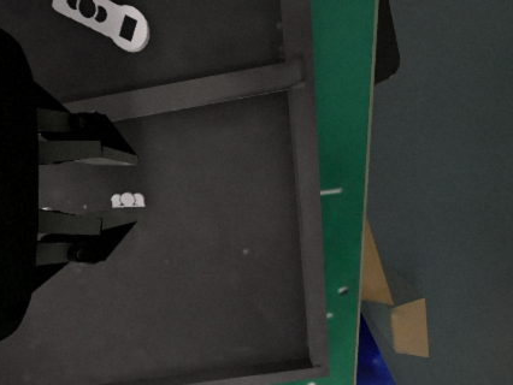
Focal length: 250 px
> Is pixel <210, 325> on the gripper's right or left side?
right
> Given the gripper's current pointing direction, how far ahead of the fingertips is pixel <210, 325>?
8.1 cm
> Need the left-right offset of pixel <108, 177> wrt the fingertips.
left 2.3 cm
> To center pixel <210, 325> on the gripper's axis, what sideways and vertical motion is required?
right 4.6 cm / down 13.1 cm
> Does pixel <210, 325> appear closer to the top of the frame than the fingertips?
no
